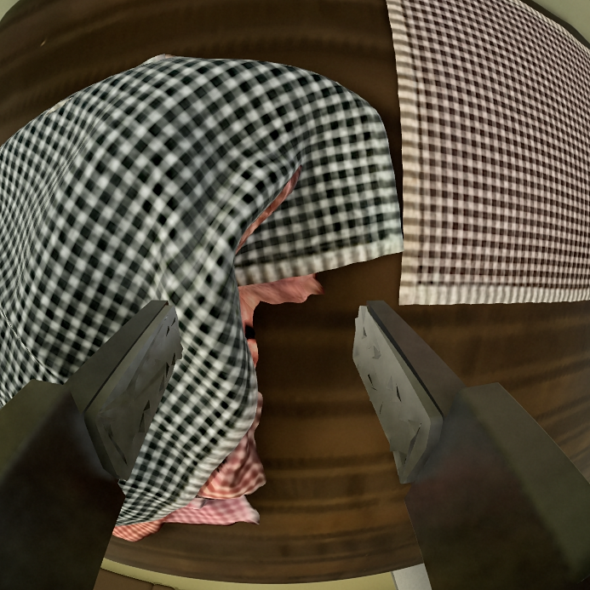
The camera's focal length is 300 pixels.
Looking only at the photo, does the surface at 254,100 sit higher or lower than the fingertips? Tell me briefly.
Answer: The surface at 254,100 is higher in the photo.
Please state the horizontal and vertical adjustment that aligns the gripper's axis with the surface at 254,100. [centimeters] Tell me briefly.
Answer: You'd move 0.7 cm to the left and 7.6 cm up.
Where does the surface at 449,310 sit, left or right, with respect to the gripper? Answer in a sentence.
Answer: Compared with the jaws, the surface at 449,310 is off to the right.
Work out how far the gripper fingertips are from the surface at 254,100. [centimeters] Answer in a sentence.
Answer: Measured at the fingertips, my distance to the surface at 254,100 is 11.4 cm.
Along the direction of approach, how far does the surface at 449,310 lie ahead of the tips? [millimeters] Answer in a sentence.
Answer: Looking down the gripper's axis, the fingertips are behind the surface at 449,310 by 104 mm.
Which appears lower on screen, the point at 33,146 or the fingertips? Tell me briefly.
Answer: The fingertips are lower in the photo.
